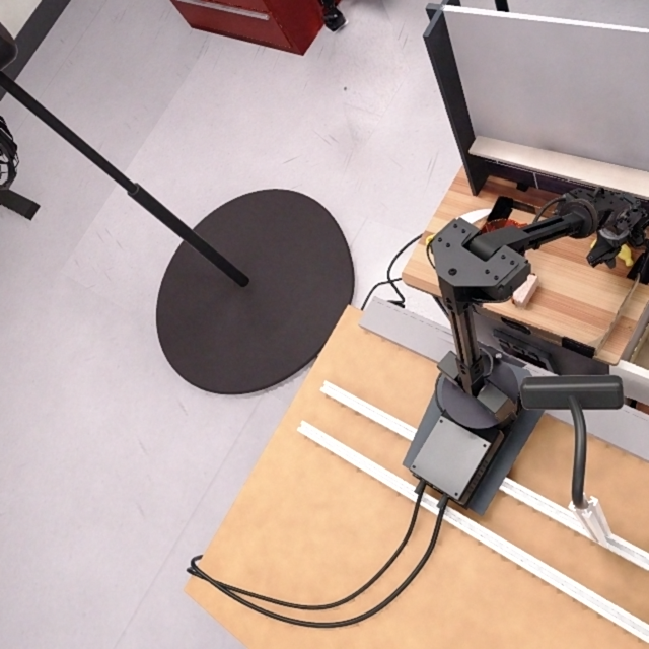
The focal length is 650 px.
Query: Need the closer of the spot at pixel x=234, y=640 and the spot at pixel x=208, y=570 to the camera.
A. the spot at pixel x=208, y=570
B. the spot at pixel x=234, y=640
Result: A.
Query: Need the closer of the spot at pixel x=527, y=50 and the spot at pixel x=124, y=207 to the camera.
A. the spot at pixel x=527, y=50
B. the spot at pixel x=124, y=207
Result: A.
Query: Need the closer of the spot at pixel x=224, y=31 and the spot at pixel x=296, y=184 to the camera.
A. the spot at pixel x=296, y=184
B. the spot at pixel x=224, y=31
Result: A.
